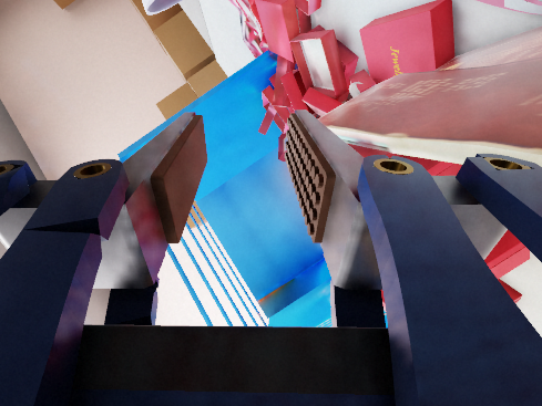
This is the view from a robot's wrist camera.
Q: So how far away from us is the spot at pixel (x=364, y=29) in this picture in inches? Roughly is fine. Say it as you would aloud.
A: Eleven inches
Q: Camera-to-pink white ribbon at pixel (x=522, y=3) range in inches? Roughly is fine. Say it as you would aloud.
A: Seven inches
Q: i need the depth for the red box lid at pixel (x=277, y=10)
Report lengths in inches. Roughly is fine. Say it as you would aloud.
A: Fourteen inches
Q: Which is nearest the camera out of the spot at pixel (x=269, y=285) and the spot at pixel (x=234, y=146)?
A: The spot at pixel (x=234, y=146)
